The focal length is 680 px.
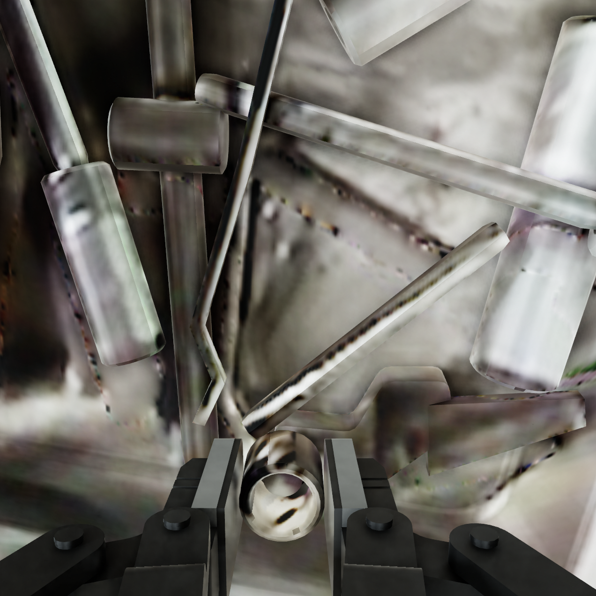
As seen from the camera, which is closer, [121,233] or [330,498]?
[330,498]

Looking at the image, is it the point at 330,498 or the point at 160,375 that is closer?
the point at 330,498

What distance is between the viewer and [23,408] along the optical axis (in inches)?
8.20

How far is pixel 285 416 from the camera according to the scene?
16.3cm

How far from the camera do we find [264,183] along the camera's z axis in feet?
0.609

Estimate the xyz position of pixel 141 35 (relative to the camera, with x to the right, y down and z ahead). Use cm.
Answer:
(-4.1, -6.8, 17.6)

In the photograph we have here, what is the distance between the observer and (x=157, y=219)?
19.0cm

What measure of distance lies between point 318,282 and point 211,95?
0.197 feet

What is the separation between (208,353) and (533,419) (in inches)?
3.47

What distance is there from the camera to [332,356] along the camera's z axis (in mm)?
160

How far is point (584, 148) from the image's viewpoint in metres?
0.154

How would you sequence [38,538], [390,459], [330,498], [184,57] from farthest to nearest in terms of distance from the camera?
[390,459] > [184,57] > [330,498] > [38,538]

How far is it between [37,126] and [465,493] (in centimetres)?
16.6

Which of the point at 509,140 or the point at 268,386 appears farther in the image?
the point at 268,386

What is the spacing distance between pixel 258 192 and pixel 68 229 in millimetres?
51

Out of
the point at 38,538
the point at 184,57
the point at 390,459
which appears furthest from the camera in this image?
the point at 390,459

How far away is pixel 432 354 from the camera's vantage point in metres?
0.199

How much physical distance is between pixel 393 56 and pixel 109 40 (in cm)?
7.4

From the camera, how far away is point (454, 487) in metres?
0.211

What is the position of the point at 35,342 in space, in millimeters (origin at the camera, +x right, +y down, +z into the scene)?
(-78, 13, 202)

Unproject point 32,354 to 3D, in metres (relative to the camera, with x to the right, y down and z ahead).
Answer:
(-0.080, 0.017, 0.203)

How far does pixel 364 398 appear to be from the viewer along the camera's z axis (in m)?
0.200

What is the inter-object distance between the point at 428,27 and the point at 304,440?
109mm
